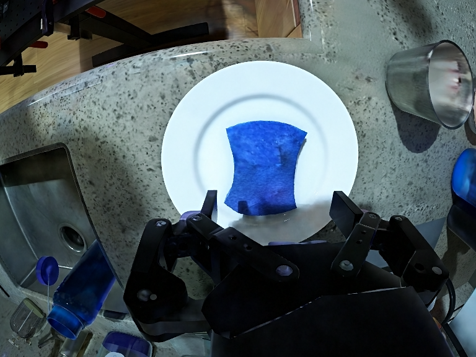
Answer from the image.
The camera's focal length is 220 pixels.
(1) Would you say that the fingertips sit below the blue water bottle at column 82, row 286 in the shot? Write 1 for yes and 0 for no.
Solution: 0.
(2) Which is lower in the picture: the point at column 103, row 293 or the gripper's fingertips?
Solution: In the picture, the point at column 103, row 293 appears lower than the gripper's fingertips.
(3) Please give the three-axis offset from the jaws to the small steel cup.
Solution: The hand-frame displacement from the fingertips to the small steel cup is 9.0 inches to the right, 4.2 inches up and 2.6 inches forward.
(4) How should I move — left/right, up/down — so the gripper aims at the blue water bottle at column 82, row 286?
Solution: Aiming the tool tip at the blue water bottle at column 82, row 286 without moving forward requires 12.2 inches to the left and 8.5 inches down.
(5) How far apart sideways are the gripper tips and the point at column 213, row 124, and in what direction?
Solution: Relative to the jaws, the side-to-side position of the point at column 213, row 124 is 2.2 inches to the left.
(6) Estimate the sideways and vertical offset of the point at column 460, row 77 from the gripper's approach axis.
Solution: The alignment correction needed for the point at column 460, row 77 in the gripper's frame is 9.0 inches to the right and 5.2 inches up.
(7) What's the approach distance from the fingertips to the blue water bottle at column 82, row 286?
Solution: Measured along the approach axis, the fingertips are short of the blue water bottle at column 82, row 286 by 2.0 inches.
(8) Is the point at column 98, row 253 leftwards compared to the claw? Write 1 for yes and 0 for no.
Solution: 1
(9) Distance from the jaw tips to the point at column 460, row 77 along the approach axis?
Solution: The axial distance from the jaws to the point at column 460, row 77 is 0.8 inches.
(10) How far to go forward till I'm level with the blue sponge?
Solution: The gripper's remaining advance to be level with the blue sponge is 2.4 inches.
